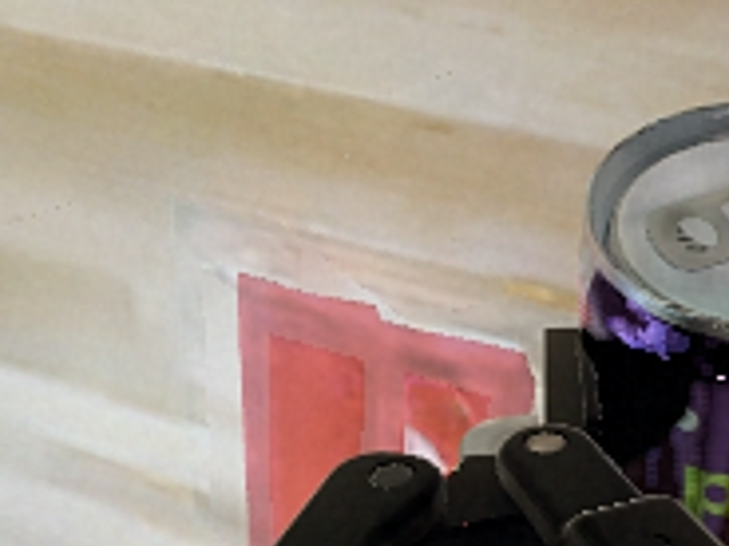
### Which one is farther, camera-wise: the surface at (580, 532) or the surface at (473, 259)?
surface at (473, 259)

### Less than 20 cm from the camera: is that where the surface at (204, 37) is?
nope

### From this vantage point, how far off is the surface at (330, 180) (centimetres)? Round it. Digits only.
38

### From where this photo was taken, how far away is the surface at (350, 92) (centimetres)? Round it. Digits only.
36

### How far away does the surface at (433, 21) sit from the point where this was shot (centimetres)? Round it. Digits only.
34

### depth from camera for the surface at (687, 251)
Report lengths in centimetres. Round it. Digits only.
13

### Give an estimate of the distance between the surface at (350, 92) and the surface at (687, 251). Report lengths in centimetres. Round it. Digits only.
24

